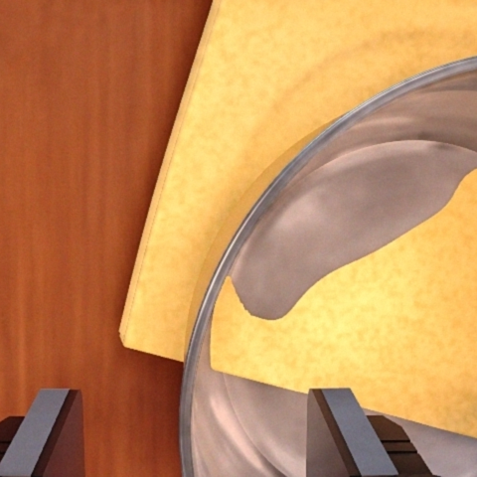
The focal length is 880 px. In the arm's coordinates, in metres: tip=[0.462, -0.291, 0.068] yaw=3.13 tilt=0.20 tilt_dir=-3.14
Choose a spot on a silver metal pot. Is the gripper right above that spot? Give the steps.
Silver metal pot: at (334, 189)
Going straight down, the gripper lands at: (190, 444)
Error right in the image ≈ 0.038 m
Error up in the image ≈ 0.039 m
Image right, in the arm's axes = (cos(yaw), sin(yaw)) = (cos(3.13), sin(3.13)) = (-1.000, 0.012)
Image up, in the arm's axes = (-sin(yaw), cos(yaw)) = (-0.012, -1.000)
Move = error right × image right + error up × image up = 0.038 × (-1.000, 0.012) + 0.039 × (-0.012, -1.000) = (-0.038, -0.039) m
Target = tip + move = (0.462, -0.291) + (-0.038, -0.039) = (0.424, -0.330) m
Length of the move = √((-0.038)² + (-0.039)²) = 0.054 m
Lined up (within 0.02 m)? 0.054 ≥ 0.02, so no
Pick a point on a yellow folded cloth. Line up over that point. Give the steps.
Yellow folded cloth: at (473, 309)
Going straight down, the gripper lands at: (190, 444)
Error right in the image ≈ 0.071 m
Error up in the image ≈ 0.012 m
Image right, in the arm's axes = (cos(yaw), sin(yaw)) = (cos(3.13), sin(3.13)) = (-1.000, 0.012)
Image up, in the arm's axes = (-sin(yaw), cos(yaw)) = (-0.012, -1.000)
Move = error right × image right + error up × image up = 0.071 × (-1.000, 0.012) + 0.012 × (-0.012, -1.000) = (-0.071, -0.011) m
Target = tip + move = (0.462, -0.291) + (-0.071, -0.011) = (0.391, -0.302) m
Length of the move = √((-0.071)² + (-0.011)²) = 0.072 m
Already lined up (within 0.02 m)? 0.072 ≥ 0.02, so no
